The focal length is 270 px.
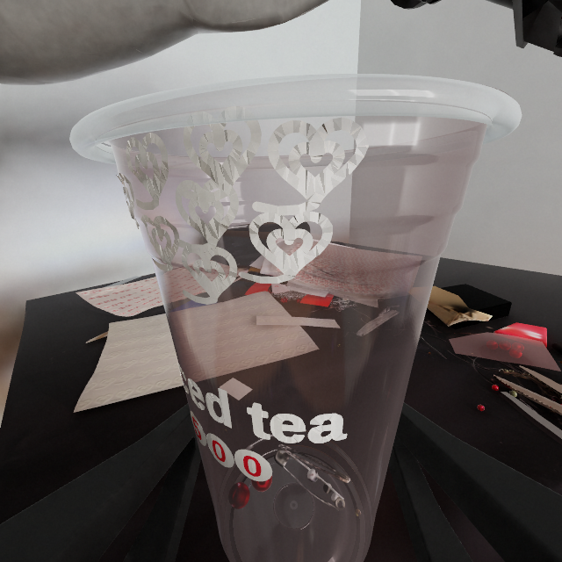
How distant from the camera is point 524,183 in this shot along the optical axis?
0.584m

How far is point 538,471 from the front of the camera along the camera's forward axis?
0.468 ft

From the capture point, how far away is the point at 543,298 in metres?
0.358

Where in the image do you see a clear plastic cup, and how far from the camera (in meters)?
(255, 172), 0.037 meters

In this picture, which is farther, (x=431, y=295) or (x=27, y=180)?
(x=27, y=180)

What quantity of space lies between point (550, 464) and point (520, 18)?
0.869 feet

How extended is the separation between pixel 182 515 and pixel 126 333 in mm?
249

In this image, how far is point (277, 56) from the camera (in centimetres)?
62.8

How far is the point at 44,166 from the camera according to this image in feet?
1.363

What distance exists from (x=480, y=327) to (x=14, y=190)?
65.3cm

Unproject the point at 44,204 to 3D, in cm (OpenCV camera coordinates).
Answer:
(-37.7, -12.2, 42.5)

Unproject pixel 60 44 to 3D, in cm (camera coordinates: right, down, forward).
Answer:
(-14.8, -15.8, 17.8)

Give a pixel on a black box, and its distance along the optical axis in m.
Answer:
(457, 300), 0.297 m

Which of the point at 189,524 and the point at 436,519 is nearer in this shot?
the point at 436,519

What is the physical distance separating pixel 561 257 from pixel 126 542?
81.8cm

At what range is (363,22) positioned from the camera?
29.93 inches

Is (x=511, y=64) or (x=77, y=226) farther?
(x=511, y=64)

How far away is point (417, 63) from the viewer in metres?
0.684

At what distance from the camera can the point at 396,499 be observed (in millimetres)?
132
